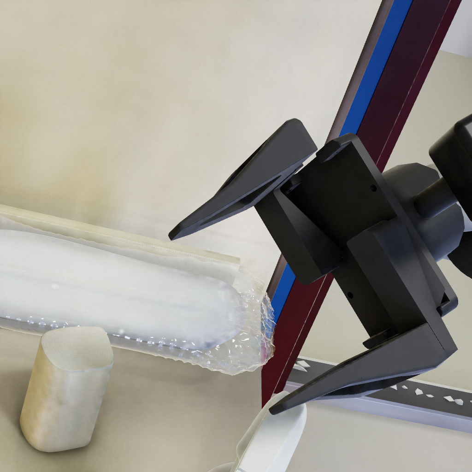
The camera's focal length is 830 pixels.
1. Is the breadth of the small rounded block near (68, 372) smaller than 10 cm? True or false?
true
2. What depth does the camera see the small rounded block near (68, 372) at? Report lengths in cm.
61.4 cm
